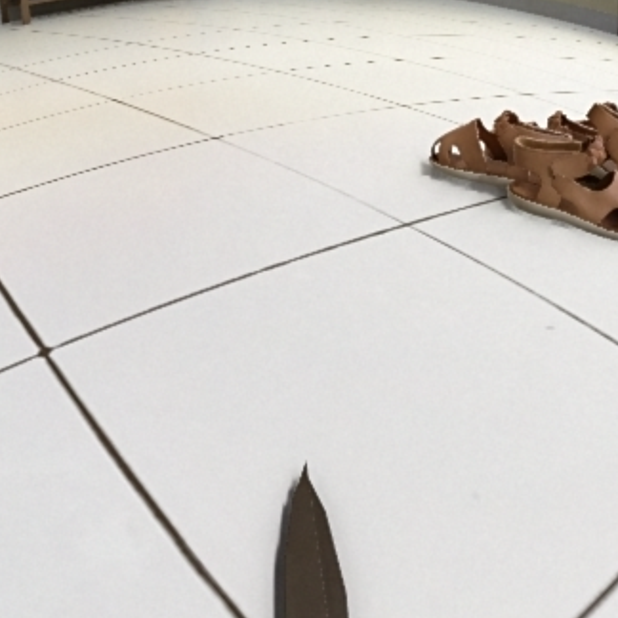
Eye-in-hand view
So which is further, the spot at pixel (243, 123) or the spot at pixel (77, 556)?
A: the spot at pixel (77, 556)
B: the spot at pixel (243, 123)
B
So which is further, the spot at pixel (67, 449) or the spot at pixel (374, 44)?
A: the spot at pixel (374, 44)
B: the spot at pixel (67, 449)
A
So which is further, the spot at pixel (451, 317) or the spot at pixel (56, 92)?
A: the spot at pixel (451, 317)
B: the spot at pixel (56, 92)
B
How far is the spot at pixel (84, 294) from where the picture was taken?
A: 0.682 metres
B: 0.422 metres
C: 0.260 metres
B
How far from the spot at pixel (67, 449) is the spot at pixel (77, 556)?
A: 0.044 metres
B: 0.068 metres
B
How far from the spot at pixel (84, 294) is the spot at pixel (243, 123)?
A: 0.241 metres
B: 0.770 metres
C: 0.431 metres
C
